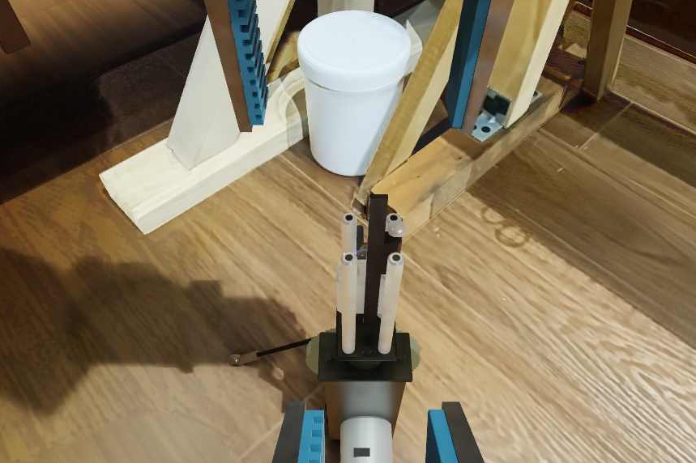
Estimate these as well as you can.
* **pixel x=245, y=83 lateral side relative to the gripper:** left
* **pixel x=225, y=65 lateral side relative to the gripper:** left
* **end effector to the tufting gun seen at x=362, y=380 axial:** 204 millimetres
